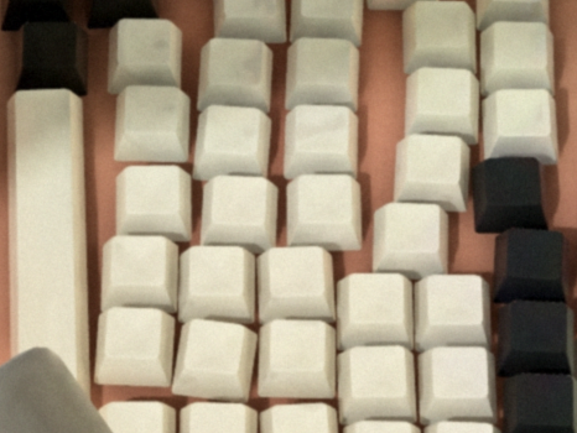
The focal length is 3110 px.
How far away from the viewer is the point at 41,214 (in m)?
0.719

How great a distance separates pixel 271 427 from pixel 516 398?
0.056 metres

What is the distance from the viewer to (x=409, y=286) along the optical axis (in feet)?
2.357

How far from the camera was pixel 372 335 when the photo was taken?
71.1 centimetres

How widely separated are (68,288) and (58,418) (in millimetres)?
392

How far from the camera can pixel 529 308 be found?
0.710 meters

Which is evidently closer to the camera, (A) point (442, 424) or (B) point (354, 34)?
(A) point (442, 424)

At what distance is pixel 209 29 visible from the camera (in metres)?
0.751

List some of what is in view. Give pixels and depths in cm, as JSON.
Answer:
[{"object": "long white keycap", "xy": [58, 184], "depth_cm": 72.2}, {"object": "white spare keycap", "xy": [223, 372], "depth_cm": 70.2}]

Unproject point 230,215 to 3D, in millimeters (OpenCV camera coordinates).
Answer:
(-13, 0, 719)

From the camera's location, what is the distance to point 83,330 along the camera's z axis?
71.2 centimetres

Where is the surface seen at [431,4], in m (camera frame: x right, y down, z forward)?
(0.034, -0.051, 0.744)

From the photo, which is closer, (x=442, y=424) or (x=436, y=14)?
(x=442, y=424)

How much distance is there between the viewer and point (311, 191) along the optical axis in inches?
28.45

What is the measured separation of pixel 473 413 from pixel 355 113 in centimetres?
8.3

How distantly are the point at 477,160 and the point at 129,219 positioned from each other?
0.084 meters

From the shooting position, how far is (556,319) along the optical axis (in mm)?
709
